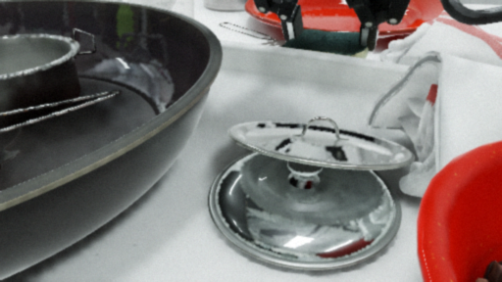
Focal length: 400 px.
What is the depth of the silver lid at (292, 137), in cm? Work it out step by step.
Real size ≈ 9.8 cm
Edge pixels: (228, 129), (412, 152)
Apparent size = √((412 − 228)² + (152 − 129)²) = 185 px
Distance = focal length × real size ÷ apparent size = 400 × 9.8 ÷ 185 = 21.2 cm
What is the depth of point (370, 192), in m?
0.190
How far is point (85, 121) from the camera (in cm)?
26.3
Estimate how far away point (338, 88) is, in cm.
31.3
